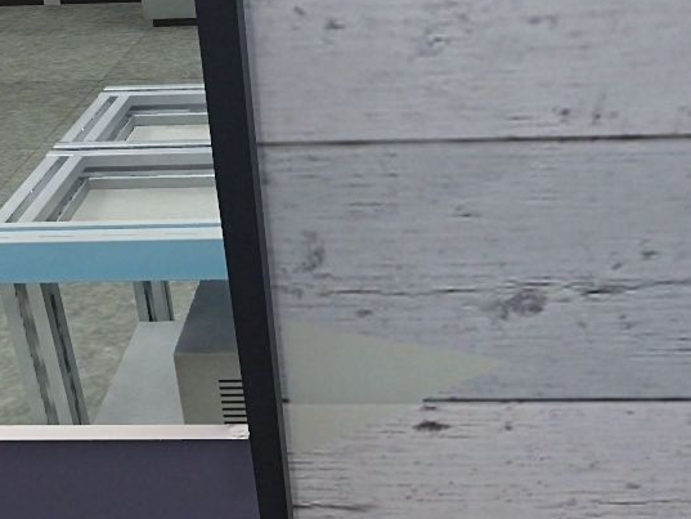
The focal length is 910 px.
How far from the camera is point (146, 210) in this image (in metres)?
0.912

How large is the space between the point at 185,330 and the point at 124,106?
0.983ft

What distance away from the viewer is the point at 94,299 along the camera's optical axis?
67.50 inches

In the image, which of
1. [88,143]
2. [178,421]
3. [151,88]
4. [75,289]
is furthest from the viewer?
[75,289]

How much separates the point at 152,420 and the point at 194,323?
0.557 feet

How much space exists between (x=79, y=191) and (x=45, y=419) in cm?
22.9

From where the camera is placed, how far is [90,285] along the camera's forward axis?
5.785 feet

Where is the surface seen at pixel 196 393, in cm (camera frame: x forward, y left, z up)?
(94.6, 15.5, -13.9)

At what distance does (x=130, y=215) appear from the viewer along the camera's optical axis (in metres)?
0.903

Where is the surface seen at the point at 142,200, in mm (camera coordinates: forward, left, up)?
(935, 208, 60)

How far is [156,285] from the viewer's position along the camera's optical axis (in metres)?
1.240

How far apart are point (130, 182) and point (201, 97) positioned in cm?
20.1

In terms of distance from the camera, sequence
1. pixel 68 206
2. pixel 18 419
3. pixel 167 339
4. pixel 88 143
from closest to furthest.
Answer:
1. pixel 68 206
2. pixel 88 143
3. pixel 167 339
4. pixel 18 419

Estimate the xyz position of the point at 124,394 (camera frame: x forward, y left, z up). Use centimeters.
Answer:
(112.0, 27.2, -16.5)

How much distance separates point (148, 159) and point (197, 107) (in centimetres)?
20.8

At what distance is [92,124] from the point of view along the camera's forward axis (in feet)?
3.455

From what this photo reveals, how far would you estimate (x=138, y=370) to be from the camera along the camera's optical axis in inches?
45.86

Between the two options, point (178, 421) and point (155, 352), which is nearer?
point (178, 421)

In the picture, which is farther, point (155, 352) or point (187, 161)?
point (155, 352)

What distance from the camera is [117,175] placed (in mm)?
962

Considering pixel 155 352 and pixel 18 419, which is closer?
pixel 155 352

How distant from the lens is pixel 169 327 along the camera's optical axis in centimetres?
125.2

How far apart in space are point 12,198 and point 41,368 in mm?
164
